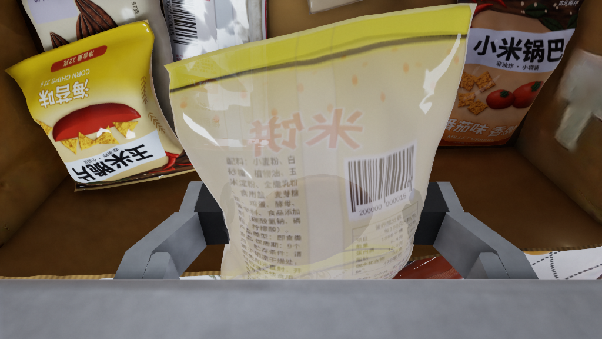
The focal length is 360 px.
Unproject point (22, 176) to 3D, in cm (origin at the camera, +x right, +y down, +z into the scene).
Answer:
(-16.2, 0.4, 20.6)

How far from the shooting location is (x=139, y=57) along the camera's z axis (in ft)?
0.601

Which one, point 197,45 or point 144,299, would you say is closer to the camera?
point 144,299

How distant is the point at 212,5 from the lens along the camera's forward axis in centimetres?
20.8

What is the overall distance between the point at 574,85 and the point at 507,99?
0.132 ft

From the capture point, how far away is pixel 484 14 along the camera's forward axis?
202 mm

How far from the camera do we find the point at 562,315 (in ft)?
0.267

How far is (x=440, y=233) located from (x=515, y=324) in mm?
46

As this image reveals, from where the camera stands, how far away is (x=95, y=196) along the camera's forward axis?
227 mm

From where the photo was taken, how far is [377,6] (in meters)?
0.218

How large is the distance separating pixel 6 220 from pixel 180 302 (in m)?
0.172

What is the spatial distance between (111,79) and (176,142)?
4.6cm

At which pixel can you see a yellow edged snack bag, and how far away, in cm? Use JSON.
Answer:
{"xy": [352, 189], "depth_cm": 10.6}

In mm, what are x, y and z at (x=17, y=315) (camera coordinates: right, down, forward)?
(-65, 34, 82)

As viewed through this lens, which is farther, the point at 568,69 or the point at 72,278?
the point at 568,69

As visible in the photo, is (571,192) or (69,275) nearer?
(69,275)

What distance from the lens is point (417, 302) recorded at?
0.084 meters

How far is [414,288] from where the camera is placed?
0.288 feet
